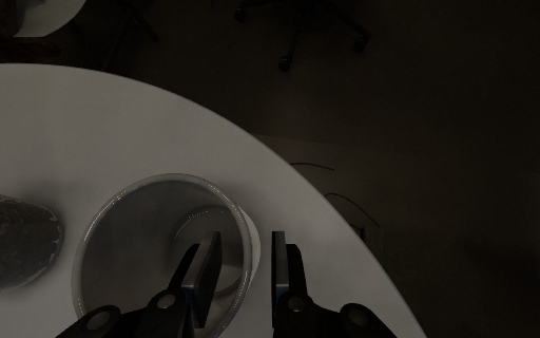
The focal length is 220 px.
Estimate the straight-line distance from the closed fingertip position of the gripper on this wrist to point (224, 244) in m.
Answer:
0.079

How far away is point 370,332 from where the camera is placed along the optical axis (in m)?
0.063

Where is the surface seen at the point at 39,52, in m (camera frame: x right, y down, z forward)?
(-0.695, -0.351, 0.676)

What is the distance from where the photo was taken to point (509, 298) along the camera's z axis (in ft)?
2.739

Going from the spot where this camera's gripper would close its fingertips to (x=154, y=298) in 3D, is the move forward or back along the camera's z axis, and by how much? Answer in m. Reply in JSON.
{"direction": "back", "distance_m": 0.044}

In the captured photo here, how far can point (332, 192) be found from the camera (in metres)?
0.954

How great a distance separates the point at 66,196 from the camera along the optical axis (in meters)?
0.208

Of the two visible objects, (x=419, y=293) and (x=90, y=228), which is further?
(x=419, y=293)

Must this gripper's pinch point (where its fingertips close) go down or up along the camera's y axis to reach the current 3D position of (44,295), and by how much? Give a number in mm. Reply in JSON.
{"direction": "down", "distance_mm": 64}

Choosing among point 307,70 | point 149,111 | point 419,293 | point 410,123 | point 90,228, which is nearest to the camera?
point 90,228

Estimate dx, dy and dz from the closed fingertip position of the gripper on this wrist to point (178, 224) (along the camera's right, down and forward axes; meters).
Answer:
(-0.065, 0.008, 0.073)

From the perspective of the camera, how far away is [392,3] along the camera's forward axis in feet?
4.195

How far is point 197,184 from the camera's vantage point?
0.368 feet

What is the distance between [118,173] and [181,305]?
0.616 feet

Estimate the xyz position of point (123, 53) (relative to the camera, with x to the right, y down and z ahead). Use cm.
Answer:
(-76.4, -60.4, 117.4)

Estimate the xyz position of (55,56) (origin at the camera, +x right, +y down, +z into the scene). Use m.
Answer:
(-0.655, -0.343, 0.685)

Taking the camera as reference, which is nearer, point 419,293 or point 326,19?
point 419,293

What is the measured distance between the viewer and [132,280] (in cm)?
13.4

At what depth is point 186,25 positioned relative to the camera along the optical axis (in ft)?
4.033

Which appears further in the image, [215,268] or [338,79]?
[338,79]

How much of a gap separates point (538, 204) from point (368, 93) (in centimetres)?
83.9

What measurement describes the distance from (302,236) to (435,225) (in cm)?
97.7

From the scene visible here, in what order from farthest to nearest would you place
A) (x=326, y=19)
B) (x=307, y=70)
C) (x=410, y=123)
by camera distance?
(x=326, y=19) → (x=307, y=70) → (x=410, y=123)

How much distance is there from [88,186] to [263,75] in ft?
3.448

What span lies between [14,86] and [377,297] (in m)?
0.419

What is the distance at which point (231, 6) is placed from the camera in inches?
50.05

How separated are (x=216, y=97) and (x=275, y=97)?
0.288 metres
